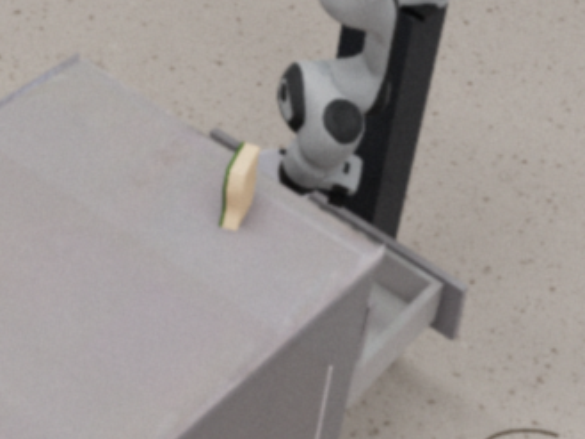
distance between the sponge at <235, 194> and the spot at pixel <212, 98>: 160 cm
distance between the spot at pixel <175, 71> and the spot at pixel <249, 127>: 27 cm
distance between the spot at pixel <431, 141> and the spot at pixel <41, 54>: 100 cm
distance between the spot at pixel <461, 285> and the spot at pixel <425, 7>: 51 cm
